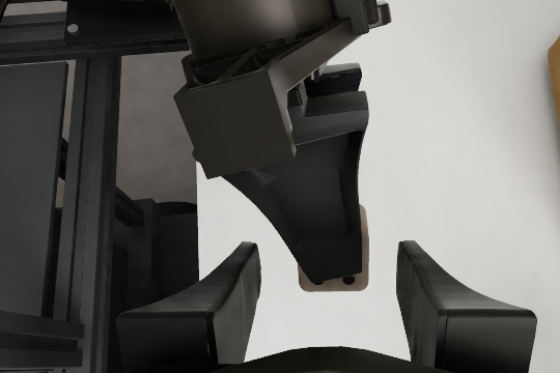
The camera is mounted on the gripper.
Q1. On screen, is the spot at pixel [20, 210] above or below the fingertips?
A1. Above.

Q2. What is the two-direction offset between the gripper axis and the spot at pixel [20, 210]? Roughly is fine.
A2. 25 centimetres to the left, then 6 centimetres down.

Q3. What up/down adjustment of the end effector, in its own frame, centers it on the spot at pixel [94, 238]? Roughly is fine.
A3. 8 centimetres down.

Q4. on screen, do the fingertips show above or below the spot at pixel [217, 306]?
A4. Above.

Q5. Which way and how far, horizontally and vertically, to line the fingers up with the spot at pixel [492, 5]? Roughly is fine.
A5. 15 centimetres to the right, then 9 centimetres up.

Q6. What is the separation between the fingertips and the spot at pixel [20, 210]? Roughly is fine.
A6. Approximately 31 centimetres.

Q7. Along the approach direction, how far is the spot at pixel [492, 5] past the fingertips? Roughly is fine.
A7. Approximately 31 centimetres.

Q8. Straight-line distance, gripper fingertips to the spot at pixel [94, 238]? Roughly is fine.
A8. Approximately 26 centimetres.

